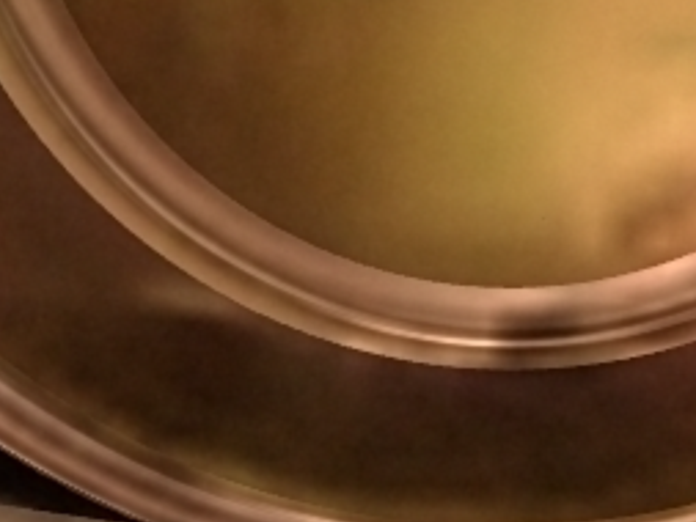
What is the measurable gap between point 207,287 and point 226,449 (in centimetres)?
1.9

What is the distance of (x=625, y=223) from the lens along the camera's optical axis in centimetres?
9.7

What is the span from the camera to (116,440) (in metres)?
0.080

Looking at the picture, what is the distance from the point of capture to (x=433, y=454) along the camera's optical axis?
0.088 metres

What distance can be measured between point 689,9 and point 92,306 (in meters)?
0.052

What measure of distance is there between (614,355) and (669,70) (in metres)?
0.025

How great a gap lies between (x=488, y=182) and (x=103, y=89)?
0.110 feet

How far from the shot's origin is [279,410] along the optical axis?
0.090m

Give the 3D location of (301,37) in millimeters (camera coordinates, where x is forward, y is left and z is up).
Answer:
(94, 4, 18)

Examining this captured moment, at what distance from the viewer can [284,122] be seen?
97 mm

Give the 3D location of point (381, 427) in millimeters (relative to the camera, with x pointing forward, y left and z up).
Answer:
(91, -3, -13)

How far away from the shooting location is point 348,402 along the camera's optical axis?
0.305 ft

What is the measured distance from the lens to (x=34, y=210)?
9.0 cm

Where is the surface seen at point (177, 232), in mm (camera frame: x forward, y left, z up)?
(101, 15, 3)

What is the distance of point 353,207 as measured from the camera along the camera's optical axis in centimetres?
10.0

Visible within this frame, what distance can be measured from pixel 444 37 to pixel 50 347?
39mm

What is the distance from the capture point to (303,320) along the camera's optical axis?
0.102 m
